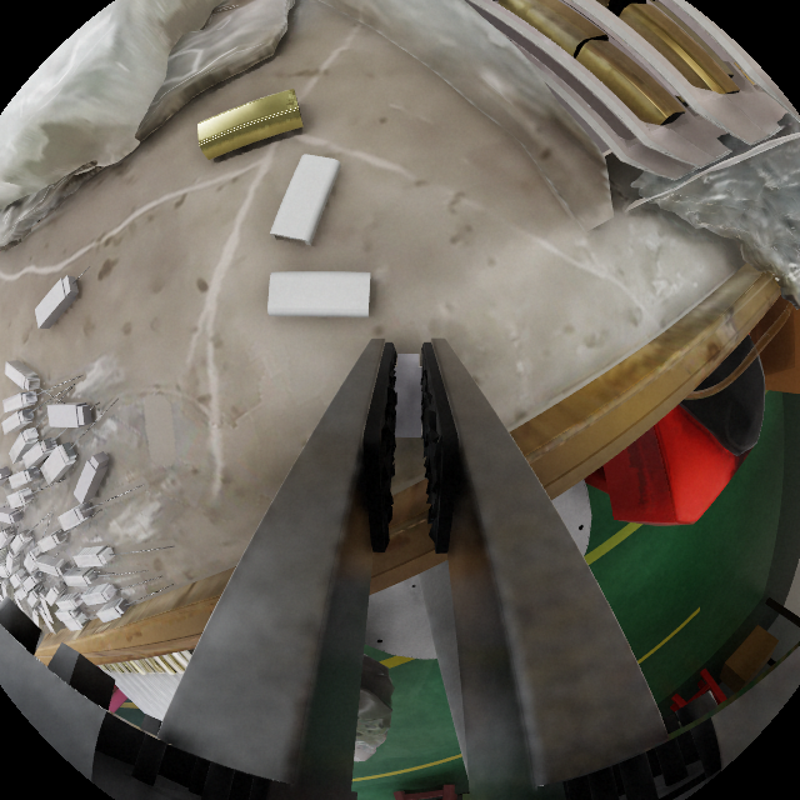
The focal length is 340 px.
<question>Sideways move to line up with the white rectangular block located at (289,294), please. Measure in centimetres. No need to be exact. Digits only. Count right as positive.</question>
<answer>-4</answer>
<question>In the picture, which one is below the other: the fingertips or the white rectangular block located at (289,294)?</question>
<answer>the fingertips</answer>
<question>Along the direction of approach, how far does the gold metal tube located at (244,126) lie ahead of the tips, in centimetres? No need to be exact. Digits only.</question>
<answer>2</answer>
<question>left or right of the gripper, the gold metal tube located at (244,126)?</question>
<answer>left</answer>
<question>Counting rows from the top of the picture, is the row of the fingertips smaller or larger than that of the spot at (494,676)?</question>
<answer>smaller</answer>
